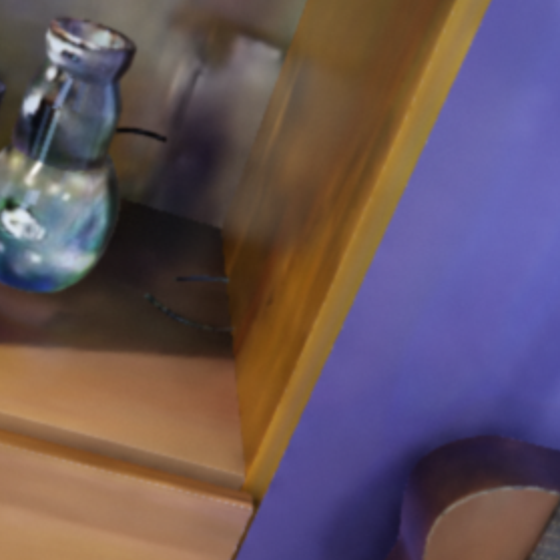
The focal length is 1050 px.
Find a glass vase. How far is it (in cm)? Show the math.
Location: (31, 231)
Edge pixels: (10, 287), (124, 34)
Apparent span = sqrt((124 - 10)^2 + (287 - 34)^2) = 277 px
Physical span: about 18.3 cm
Distance from the camera = focal length * physical span / apparent span = 1050 * 18.3 / 277 = 69.4 cm
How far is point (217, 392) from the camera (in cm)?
69.8
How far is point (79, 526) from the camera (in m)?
0.622
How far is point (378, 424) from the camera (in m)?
1.095
